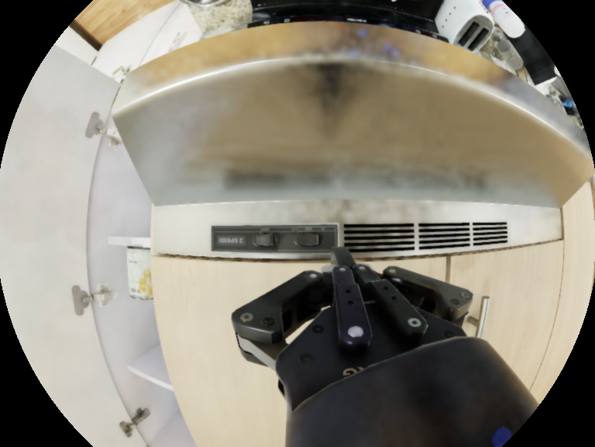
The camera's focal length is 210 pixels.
Judging by eye, the spot at column 101, row 208 is 31.6 centimetres from the camera.
Judging by eye, the spot at column 373, row 132 is 13.1 centimetres from the camera.
The Euclidean distance from the spot at column 342, row 338 to the spot at column 354, row 32 measures 15.3 centimetres.
From the lens, the spot at column 317, row 126 is about 13.0 centimetres away.
Relative to the camera, the spot at column 354, row 32 sits at a depth of 8.2 centimetres.
distance from the spot at column 317, row 126 to the spot at column 208, row 79 is roughly 7.7 centimetres
Out of the spot at column 342, row 338 and the spot at column 208, row 79, closest to the camera is the spot at column 342, row 338.
